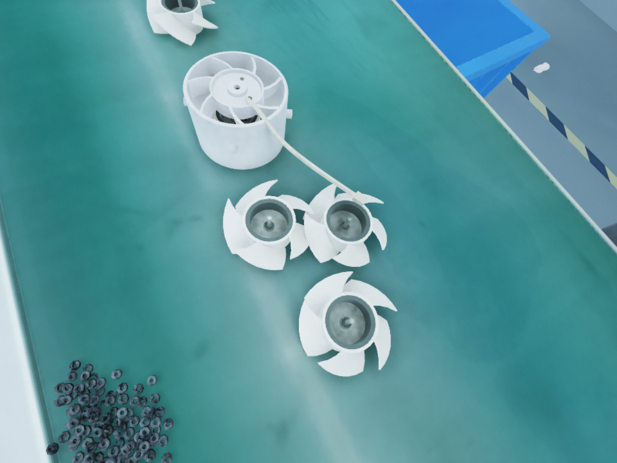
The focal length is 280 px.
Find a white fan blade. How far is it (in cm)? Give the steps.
Pixel: (321, 318)
Edges: (304, 296), (388, 355)
Apparent size = √((388 − 304)² + (355 − 296)²) = 103 px
True size ≈ 4.5 cm
Distance from the camera = focal length × true size / apparent size = 280 × 4.5 / 103 = 12.2 cm
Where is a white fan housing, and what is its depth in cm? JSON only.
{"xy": [262, 89], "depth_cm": 14.0}
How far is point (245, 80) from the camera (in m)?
0.14
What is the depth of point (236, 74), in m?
0.14
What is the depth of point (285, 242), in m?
0.14
